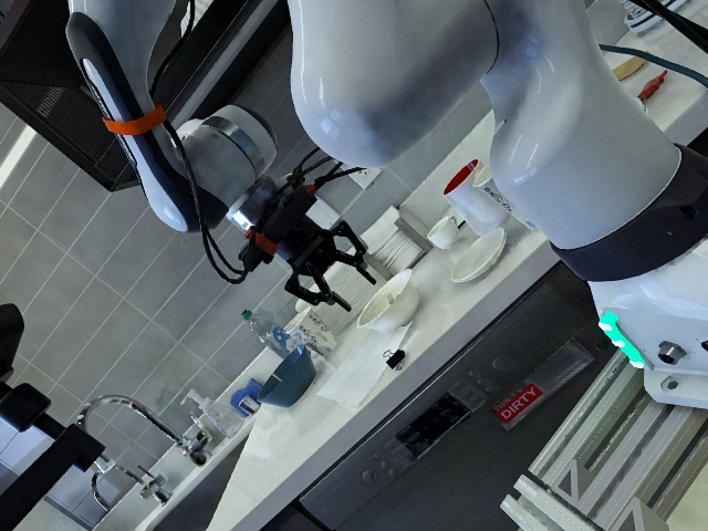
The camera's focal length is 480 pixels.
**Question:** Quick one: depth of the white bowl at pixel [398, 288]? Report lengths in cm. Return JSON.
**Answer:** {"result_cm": 100.0}

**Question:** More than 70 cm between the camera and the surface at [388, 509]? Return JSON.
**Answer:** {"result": true}

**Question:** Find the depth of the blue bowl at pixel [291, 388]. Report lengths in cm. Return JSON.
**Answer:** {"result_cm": 111.9}

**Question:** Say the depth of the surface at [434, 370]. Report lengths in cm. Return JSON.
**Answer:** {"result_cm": 76.2}

